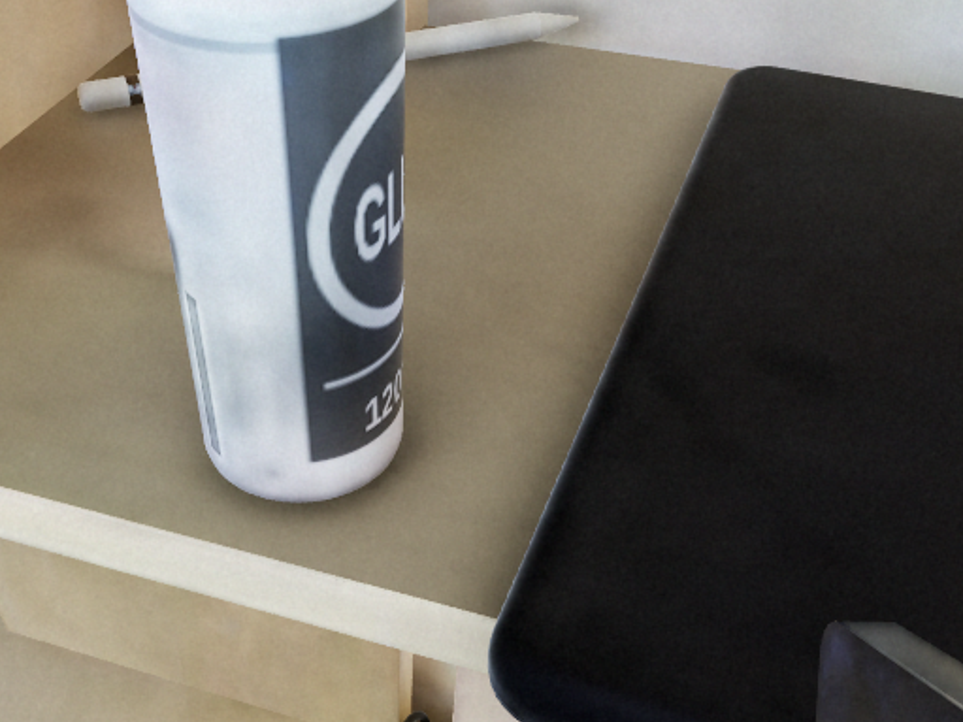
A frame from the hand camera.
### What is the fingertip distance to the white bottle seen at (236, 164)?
85 mm

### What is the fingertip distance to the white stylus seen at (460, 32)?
299 mm

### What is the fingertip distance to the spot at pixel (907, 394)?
155 mm

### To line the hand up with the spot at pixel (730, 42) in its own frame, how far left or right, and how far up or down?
122 mm to the right, 138 mm up

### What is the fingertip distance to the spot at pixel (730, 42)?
340 mm

